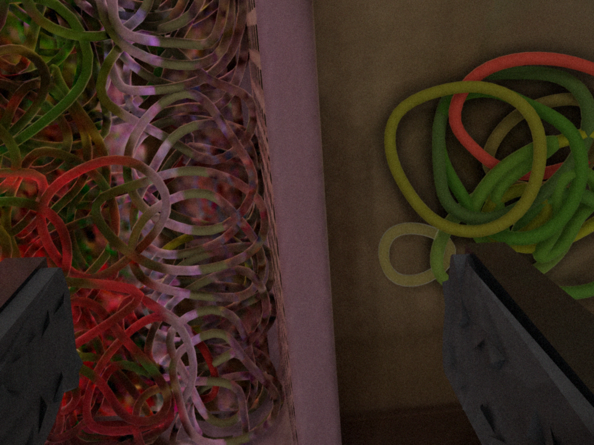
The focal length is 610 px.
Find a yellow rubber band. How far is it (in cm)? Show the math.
Location: (417, 99)
Edge pixels: (393, 177), (546, 139)
Apparent size = √((546 - 393)² + (177 - 139)²) = 158 px
Physical size ≈ 3.3 cm
Distance from the camera = focal length × physical size / apparent size = 610 × 3.3 / 158 = 12.7 cm
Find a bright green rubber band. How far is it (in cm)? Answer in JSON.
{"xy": [573, 204], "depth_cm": 13.8}
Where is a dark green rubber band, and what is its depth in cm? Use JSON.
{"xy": [488, 218], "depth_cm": 14.1}
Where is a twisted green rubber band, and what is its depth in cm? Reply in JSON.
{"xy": [505, 180], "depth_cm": 14.0}
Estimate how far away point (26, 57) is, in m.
0.13
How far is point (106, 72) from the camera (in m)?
0.12
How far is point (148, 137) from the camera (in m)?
0.14
